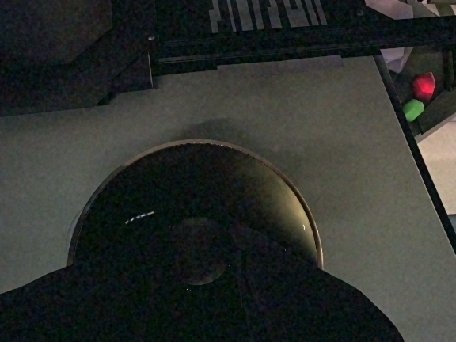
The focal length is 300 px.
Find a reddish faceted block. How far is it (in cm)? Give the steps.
Position in the image: (426, 83)
Edge pixels: (419, 74), (428, 99)
Span in the image = sqrt((428 - 419)^2 + (99 - 74)^2) = 27 px
True span: about 4.6 cm
Depth = focal length * true span / span in the image = 300 * 4.6 / 27 = 51.1 cm
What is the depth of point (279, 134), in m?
0.270
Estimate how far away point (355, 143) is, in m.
0.270
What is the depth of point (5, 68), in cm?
24.4
